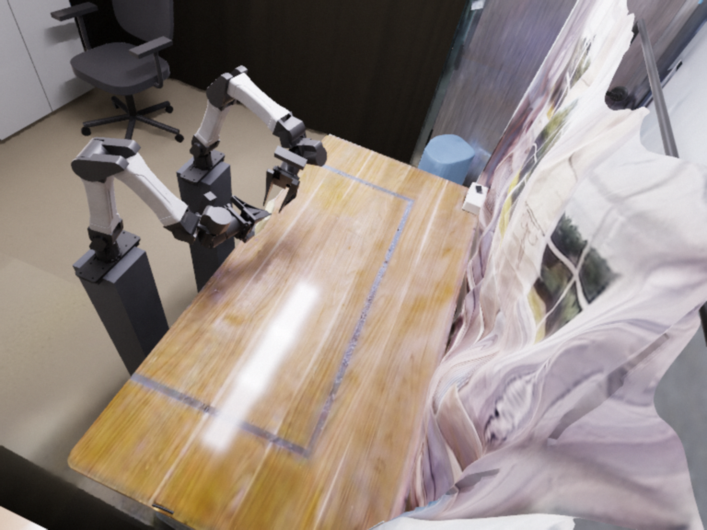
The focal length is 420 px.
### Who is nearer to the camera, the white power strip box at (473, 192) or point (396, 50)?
The white power strip box at (473, 192)

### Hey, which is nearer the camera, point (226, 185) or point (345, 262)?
Point (345, 262)

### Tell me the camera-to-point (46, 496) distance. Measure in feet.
5.2 ft

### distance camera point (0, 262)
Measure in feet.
7.1 ft

